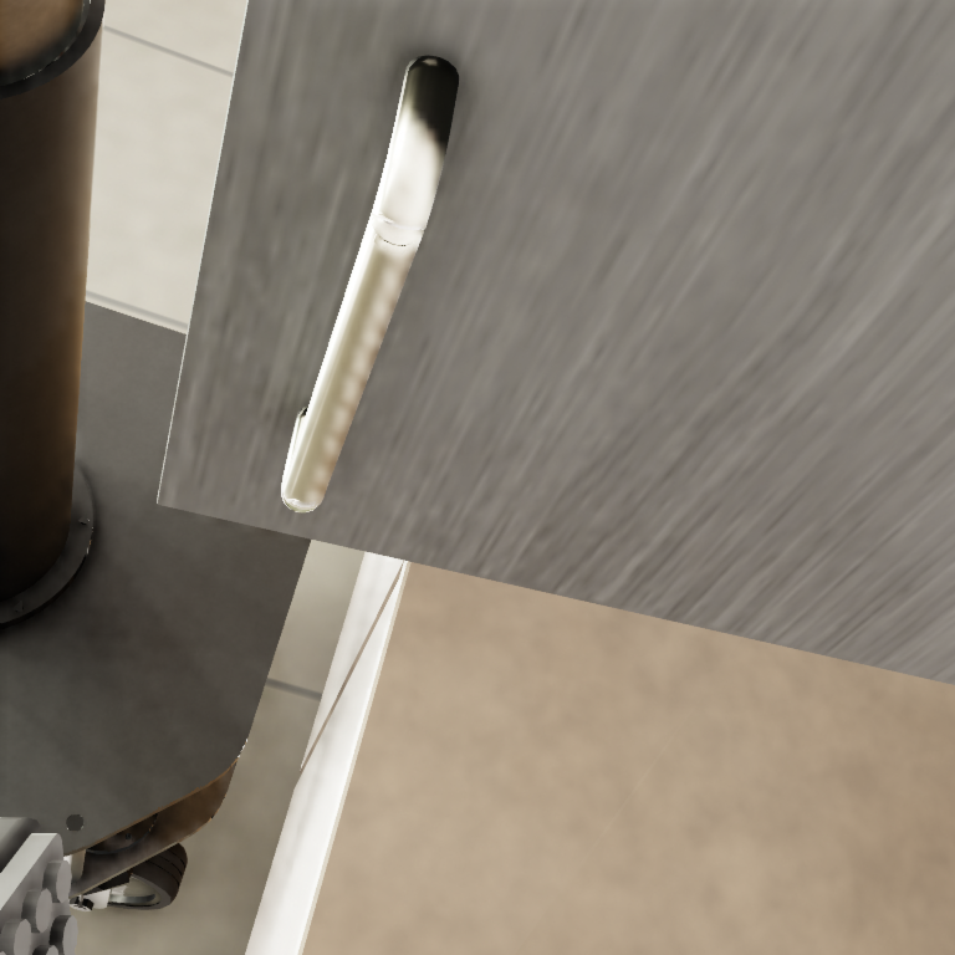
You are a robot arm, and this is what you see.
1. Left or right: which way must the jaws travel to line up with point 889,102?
Easy: right.
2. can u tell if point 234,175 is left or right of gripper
I'm going with left.
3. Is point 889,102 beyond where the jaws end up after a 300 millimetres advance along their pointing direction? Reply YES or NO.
NO
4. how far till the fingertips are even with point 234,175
197 millimetres more.
